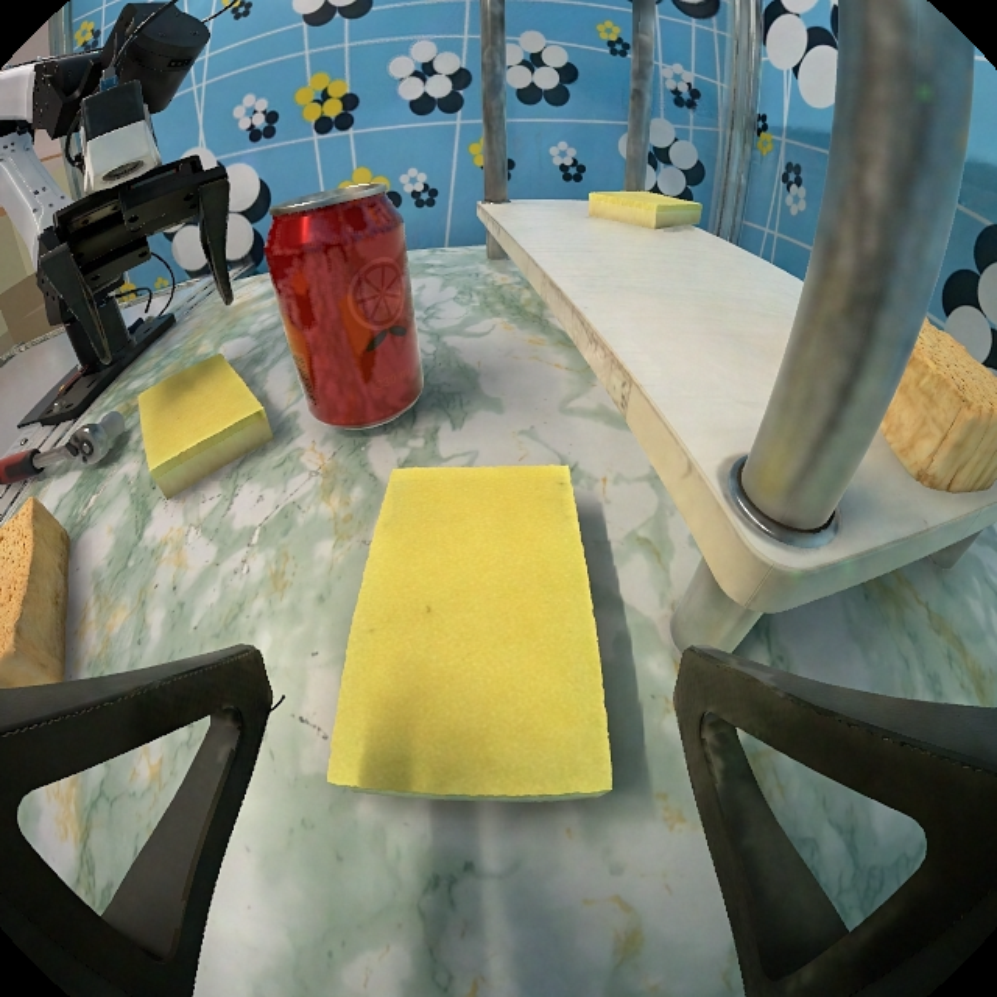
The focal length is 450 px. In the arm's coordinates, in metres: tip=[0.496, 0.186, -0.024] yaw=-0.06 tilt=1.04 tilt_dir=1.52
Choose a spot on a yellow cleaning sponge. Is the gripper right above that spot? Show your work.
Yellow cleaning sponge: pixel (489, 701)
Spot straight below the gripper: (477, 733)
Offset right in the image ≈ 0.003 m
Offset up in the image ≈ 0.008 m
Image right, in the arm's axes = (cos(yaw), sin(yaw)) = (cos(-0.06), sin(-0.06)) = (0.998, -0.060)
Image up, in the arm's axes = (-sin(yaw), cos(yaw)) = (0.060, 0.998)
Move = offset right * image right + offset up * image up = 0.003 * (0.998, -0.060) + 0.008 * (0.060, 0.998) = (0.003, 0.008) m
Target = tip + move = (0.496, 0.186) + (0.003, 0.008) = (0.499, 0.194) m
Length of the move = sqrt(0.003^2 + 0.008^2) = 0.009 m
Lined up (within 0.02 m)? 0.009 < 0.02, so yes
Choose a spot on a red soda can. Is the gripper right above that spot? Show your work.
Red soda can: pixel (317, 246)
Spot straight below the gripper: (477, 733)
Offset right in the image ≈ -0.065 m
Offset up in the image ≈ 0.145 m
Image right, in the arm's axes = (cos(yaw), sin(yaw)) = (cos(-0.06), sin(-0.06)) = (0.998, -0.060)
Image up, in the arm's axes = (-sin(yaw), cos(yaw)) = (0.060, 0.998)
Move = offset right * image right + offset up * image up = -0.065 * (0.998, -0.060) + 0.145 * (0.060, 0.998) = (-0.056, 0.149) m
Target = tip + move = (0.496, 0.186) + (-0.056, 0.149) = (0.440, 0.335) m
Length of the move = sqrt((-0.056)^2 + 0.149^2) = 0.159 m
Lined up (within 0.02 m)? 0.159 >= 0.02, so no
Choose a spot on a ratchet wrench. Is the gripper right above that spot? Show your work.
Ratchet wrench: pixel (88, 441)
Spot straight below the gripper: (477, 733)
Offset right in the image ≈ -0.254 m
Offset up in the image ≈ 0.138 m
Image right, in the arm's axes = (cos(yaw), sin(yaw)) = (cos(-0.06), sin(-0.06)) = (0.998, -0.060)
Image up, in the arm's axes = (-sin(yaw), cos(yaw)) = (0.060, 0.998)
Move = offset right * image right + offset up * image up = -0.254 * (0.998, -0.060) + 0.138 * (0.060, 0.998) = (-0.245, 0.153) m
Target = tip + move = (0.496, 0.186) + (-0.245, 0.153) = (0.251, 0.339) m
Length of the move = sqrt((-0.245)^2 + 0.153^2) = 0.289 m
Lined up (within 0.02 m)? 0.289 >= 0.02, so no
